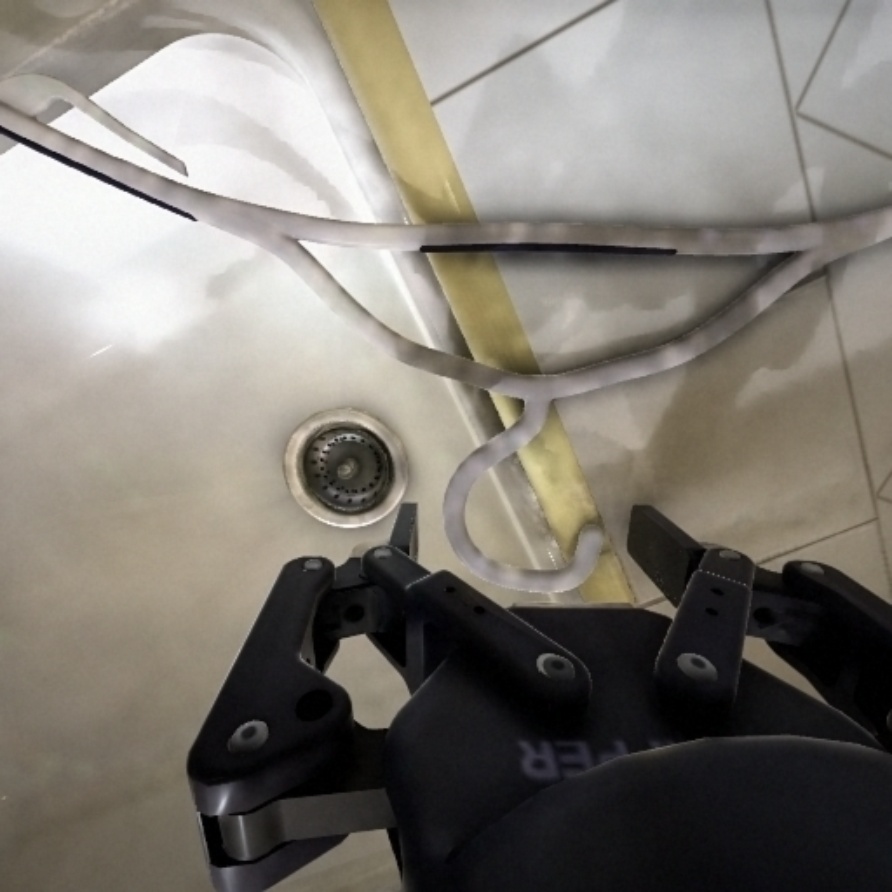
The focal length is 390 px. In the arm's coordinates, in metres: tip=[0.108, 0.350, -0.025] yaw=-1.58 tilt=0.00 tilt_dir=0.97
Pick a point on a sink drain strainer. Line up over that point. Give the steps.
Sink drain strainer: at (330, 467)
Spot straight below the gripper: (509, 492)
Gap right in the image ≈ -0.143 m
Gap up in the image ≈ -0.047 m (measured in the arm's xy plane; from this camera angle, the point appears above the landing spot)
Image right, in the arm's axes = (cos(yaw), sin(yaw)) = (cos(-1.58), sin(-1.58)) = (-0.009, -1.000)
Image up, in the arm's axes = (-sin(yaw), cos(yaw)) = (1.000, -0.009)
Move = gap right × image right + gap up × image up = -0.143 × (-0.009, -1.000) + (-0.047) × (1.000, -0.009) = (-0.046, 0.143) m
Goal = tip + move = (0.108, 0.350) + (-0.046, 0.143) = (0.062, 0.493) m
Distance to move = √((-0.046)² + 0.143²) = 0.150 m
Lined up before moving (within 0.02 m)? 0.150 ≥ 0.02, so no
